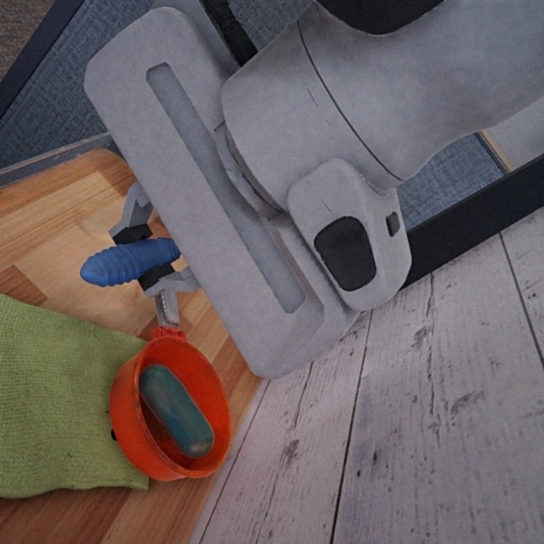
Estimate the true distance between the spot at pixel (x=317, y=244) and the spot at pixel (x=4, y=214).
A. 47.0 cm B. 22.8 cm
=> B. 22.8 cm
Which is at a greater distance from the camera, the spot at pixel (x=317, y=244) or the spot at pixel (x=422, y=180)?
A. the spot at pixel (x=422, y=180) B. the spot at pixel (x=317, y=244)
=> A. the spot at pixel (x=422, y=180)
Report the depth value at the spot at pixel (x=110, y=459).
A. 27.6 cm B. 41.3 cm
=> A. 27.6 cm
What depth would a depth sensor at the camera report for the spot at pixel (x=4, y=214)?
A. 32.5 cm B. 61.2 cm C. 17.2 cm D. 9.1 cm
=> A. 32.5 cm
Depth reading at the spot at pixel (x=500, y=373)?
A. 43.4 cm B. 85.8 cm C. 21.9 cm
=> C. 21.9 cm
